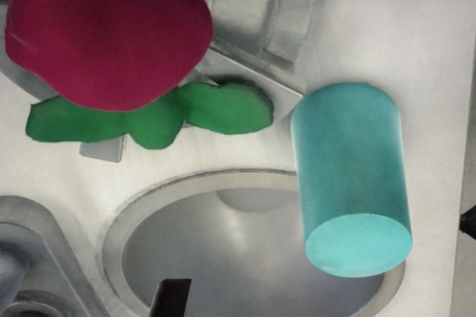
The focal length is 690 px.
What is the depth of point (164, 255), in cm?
42.6
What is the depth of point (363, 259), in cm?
26.2
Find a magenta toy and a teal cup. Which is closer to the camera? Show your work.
Magenta toy: at (88, 56), depth ≈ 19.4 cm
Teal cup: at (368, 233), depth ≈ 25.0 cm
Depths: 19.4 < 25.0
Answer: magenta toy
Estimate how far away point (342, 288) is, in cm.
42.2
